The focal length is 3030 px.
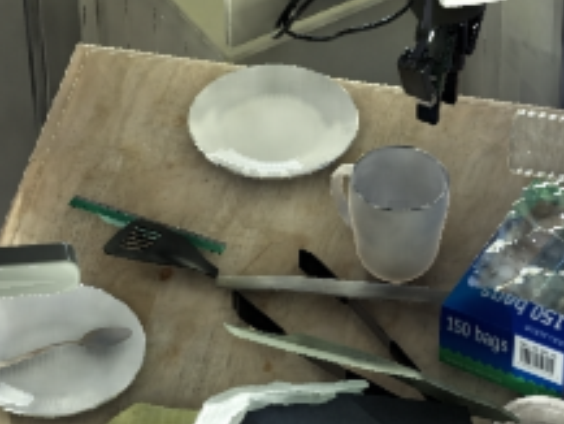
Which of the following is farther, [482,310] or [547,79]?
[547,79]

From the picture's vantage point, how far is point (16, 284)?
7.710 feet

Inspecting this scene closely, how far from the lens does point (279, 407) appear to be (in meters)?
2.495

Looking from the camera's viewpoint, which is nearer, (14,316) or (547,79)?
(14,316)

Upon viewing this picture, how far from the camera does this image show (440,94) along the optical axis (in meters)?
2.829

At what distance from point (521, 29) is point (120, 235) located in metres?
0.678

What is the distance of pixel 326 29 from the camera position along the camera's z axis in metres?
3.325

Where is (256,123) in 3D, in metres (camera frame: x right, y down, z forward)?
(-0.026, -0.089, 3.054)

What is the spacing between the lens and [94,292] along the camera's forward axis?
9.394ft

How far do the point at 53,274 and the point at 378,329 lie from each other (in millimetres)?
548

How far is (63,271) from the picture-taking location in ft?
7.713

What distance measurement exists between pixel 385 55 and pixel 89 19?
0.399m

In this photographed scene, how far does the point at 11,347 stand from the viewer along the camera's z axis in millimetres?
2829

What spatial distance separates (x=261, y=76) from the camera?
3094 mm

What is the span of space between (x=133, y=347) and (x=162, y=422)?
0.384 feet

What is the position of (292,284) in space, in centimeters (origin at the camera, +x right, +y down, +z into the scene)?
(1.0, 6.9, 286.0)
